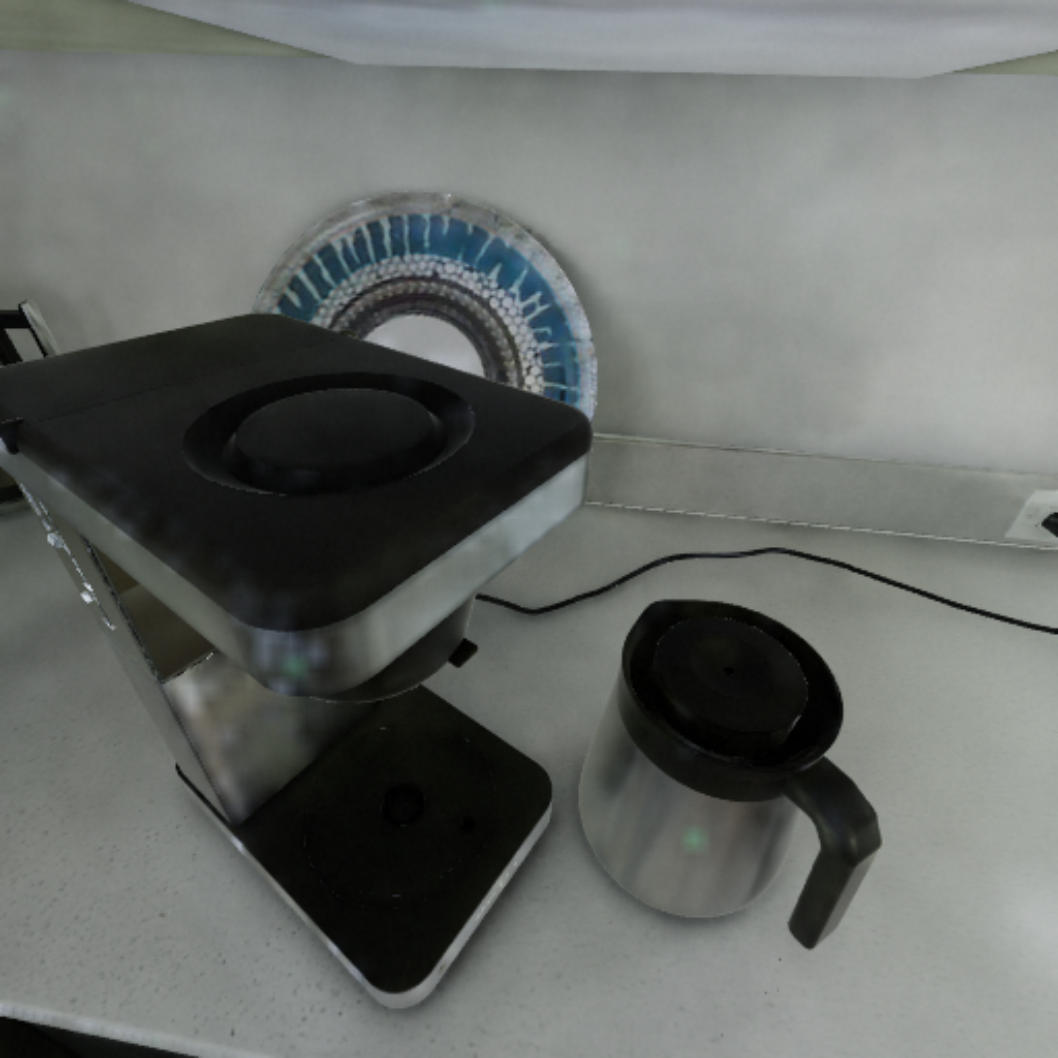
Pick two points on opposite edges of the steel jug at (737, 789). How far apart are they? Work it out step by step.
Actual size ≈ 20.3 cm
Edge pixels: (695, 917), (791, 629)
Apparent size = √((791 − 695)² + (917 − 629)²) = 304 px
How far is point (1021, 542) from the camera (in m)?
0.77
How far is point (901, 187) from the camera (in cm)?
57.6
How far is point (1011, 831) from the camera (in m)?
0.45
